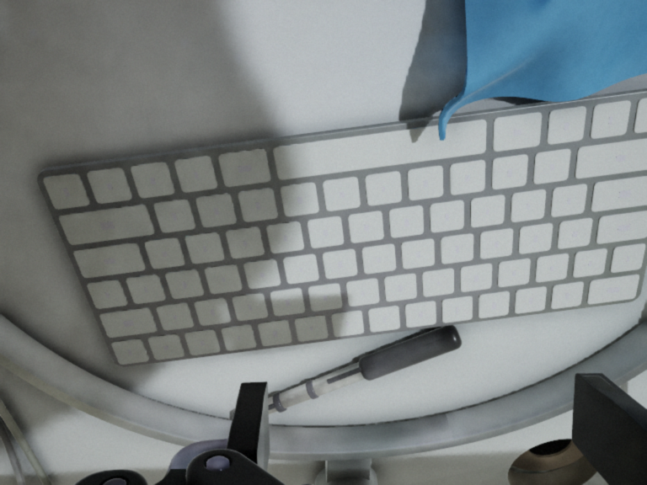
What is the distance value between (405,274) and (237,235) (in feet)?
0.28

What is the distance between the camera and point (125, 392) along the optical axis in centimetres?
31.1

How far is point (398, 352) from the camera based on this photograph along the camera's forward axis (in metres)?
0.30

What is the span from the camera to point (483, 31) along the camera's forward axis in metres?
0.19

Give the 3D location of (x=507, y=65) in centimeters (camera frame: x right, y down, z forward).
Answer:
(6.6, -6.3, 19.7)

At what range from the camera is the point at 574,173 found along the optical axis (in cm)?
25.0

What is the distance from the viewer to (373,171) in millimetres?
245

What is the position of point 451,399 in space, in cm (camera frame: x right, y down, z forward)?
(7.8, 9.6, 33.7)

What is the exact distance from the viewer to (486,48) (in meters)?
0.19

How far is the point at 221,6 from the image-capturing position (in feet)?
0.69

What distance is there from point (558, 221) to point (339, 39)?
135 millimetres

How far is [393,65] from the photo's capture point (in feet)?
0.74

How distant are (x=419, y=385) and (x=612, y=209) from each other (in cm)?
14.5

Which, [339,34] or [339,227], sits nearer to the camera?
[339,34]

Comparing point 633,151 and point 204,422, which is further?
point 204,422

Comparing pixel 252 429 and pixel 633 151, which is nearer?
pixel 252 429

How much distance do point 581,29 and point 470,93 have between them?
45 mm
